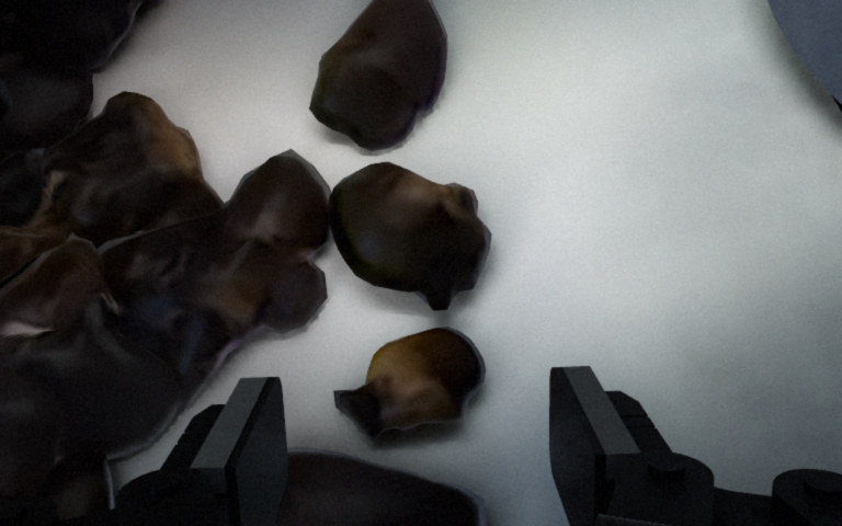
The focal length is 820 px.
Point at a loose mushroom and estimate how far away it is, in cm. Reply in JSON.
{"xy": [431, 395], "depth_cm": 19.5}
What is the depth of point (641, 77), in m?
0.24
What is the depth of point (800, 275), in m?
0.22
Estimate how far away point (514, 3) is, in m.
0.25
